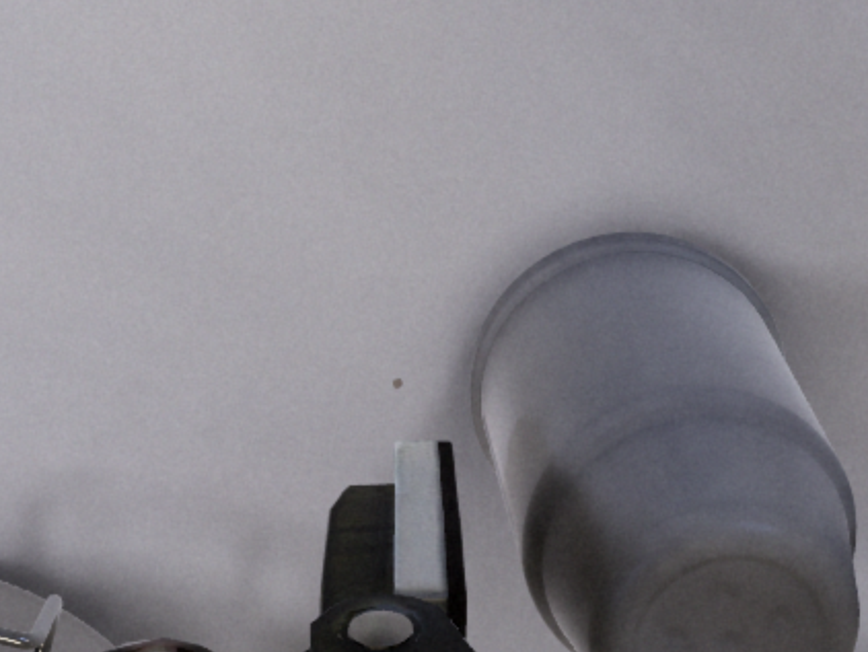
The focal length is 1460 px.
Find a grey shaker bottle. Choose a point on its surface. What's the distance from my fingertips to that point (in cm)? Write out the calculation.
Where the fingertips would meet: at (666, 499), depth ≈ 17.2 cm
Grey shaker bottle: at (704, 556), depth ≈ 14.3 cm
Forward = object depth − fingertip depth = 14.3 − 17.2 = -2.9 cm
Right of the fingertips ≈ 0.0 cm
Down from the fingertips ≈ 0.2 cm
Distance = √(forward² + right² + down²) = √((-2.9)² + 0.0² + 0.2²) = 2.9 cm
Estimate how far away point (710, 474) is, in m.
0.15
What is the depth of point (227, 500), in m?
0.22
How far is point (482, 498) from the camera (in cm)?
21.9
